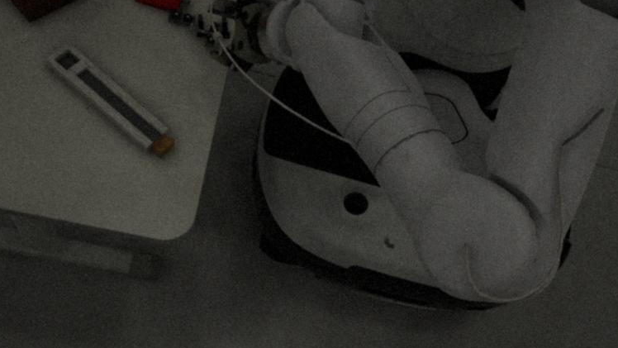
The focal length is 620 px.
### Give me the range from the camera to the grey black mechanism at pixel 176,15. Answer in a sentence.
From the lens, the grey black mechanism at pixel 176,15 is about 95.9 centimetres away.

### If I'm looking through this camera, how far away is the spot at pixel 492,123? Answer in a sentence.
The spot at pixel 492,123 lies at roughly 106.8 centimetres from the camera.

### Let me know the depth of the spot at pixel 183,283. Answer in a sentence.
Looking through the camera, the spot at pixel 183,283 is about 142.6 centimetres away.

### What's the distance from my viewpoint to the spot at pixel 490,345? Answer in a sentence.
As far as I can tell, the spot at pixel 490,345 is 155.8 centimetres from the camera.

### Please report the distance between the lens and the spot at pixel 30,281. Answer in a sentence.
The estimated depth of the spot at pixel 30,281 from the camera is 134.4 centimetres.

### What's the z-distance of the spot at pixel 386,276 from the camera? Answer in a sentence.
In this image, the depth of the spot at pixel 386,276 is roughly 125.6 centimetres.

